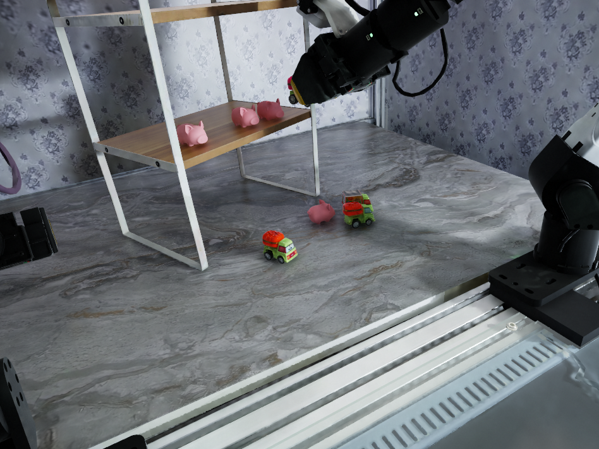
The depth at the pink plastic toy @ [244, 117] is 26 inches.
In the real scene, the pink plastic toy @ [244, 117] and the spot at pixel [256, 10] are separated by 6 inches, point to point.
The spot at pixel [256, 10] is at a depth of 23 inches.
